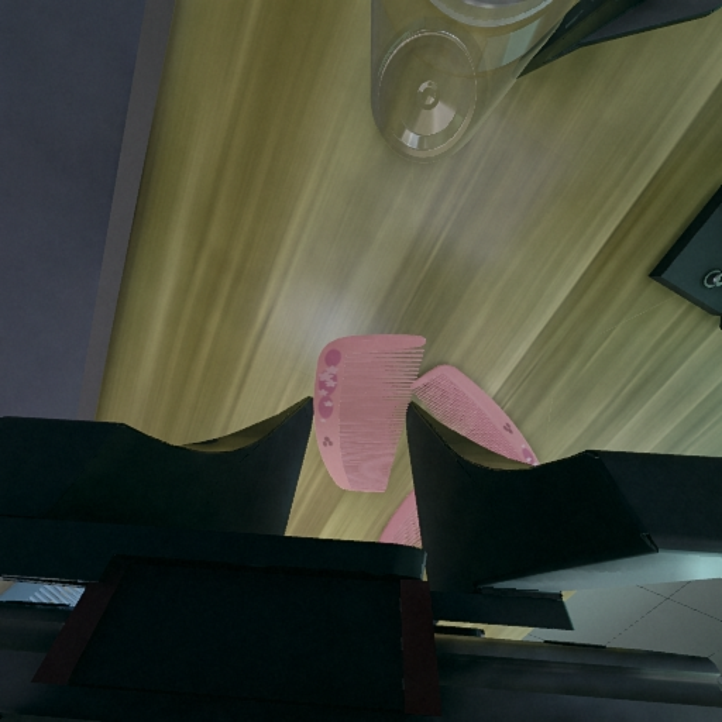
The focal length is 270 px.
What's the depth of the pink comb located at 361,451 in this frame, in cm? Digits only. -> 19.0
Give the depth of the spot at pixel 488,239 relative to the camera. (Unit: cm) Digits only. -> 22.1
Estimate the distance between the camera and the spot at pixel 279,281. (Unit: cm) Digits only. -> 23.5
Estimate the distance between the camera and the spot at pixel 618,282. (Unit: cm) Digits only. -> 23.0
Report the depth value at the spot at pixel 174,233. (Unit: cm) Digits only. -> 22.5
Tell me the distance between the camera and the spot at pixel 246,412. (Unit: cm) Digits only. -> 27.8
